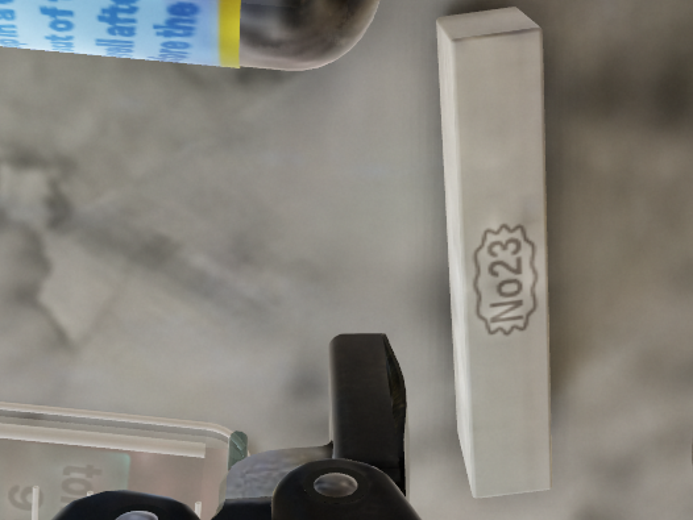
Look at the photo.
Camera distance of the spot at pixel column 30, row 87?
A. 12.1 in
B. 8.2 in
B
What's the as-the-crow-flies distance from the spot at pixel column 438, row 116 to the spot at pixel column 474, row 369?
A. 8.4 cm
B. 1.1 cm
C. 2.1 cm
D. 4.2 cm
D
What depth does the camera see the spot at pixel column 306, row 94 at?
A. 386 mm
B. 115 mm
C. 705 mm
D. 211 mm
D
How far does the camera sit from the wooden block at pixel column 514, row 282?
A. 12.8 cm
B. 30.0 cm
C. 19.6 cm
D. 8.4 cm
C
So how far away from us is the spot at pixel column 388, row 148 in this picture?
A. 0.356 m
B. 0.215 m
B
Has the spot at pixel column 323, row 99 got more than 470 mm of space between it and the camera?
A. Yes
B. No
B
